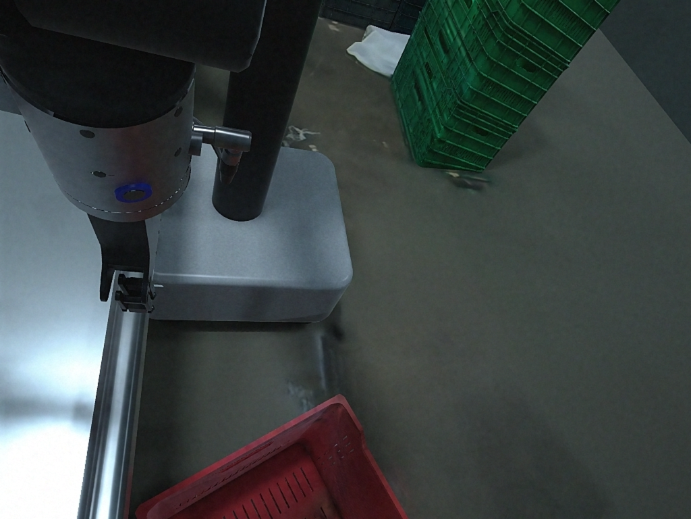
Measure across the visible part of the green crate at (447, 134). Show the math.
Physical span: about 63.2 cm
Edge pixels: (398, 62), (485, 168)
Span in the image = sqrt((485 - 398)^2 + (168 - 62)^2) = 137 px
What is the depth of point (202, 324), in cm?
121.2
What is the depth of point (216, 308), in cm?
110.6
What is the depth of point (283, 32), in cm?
73.3
